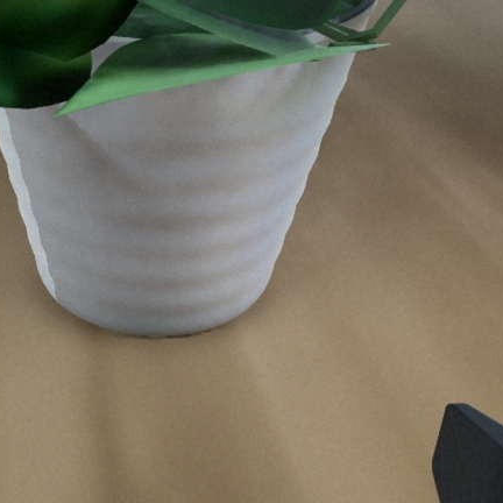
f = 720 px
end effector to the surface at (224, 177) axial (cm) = 7.1
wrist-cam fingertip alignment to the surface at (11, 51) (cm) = left 2.3 and up 5.4
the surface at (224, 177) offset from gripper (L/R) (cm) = right 1.6
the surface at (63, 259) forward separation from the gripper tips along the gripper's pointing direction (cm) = 8.8
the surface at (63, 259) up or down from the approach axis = down
